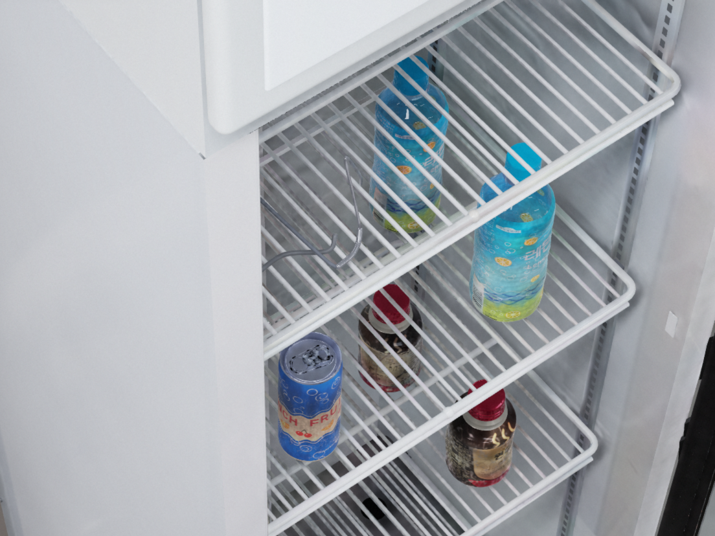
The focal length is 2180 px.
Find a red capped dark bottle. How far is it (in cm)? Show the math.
Position in the image: (479, 445)
Endpoints: (445, 442), (512, 442)
Span in pixels = 512 - 445 = 67 px
Real span ≈ 6.7 cm
Distance from the camera = focal length · real span / span in pixels = 2180 · 6.7 / 67 = 218.0 cm
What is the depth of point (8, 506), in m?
2.340
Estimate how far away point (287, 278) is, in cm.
233.7
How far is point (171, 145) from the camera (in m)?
1.329
